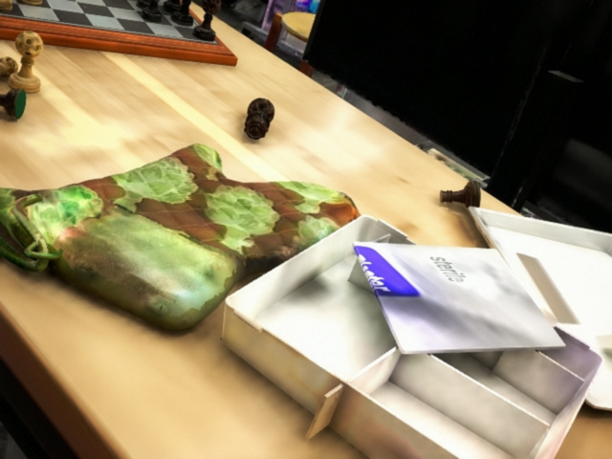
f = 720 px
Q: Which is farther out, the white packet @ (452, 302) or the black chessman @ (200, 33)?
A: the black chessman
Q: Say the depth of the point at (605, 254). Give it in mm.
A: ~822 mm
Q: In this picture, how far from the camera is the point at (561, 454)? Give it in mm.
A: ~511 mm
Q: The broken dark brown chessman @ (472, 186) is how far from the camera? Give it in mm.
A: ~788 mm
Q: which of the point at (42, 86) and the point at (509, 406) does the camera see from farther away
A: the point at (42, 86)
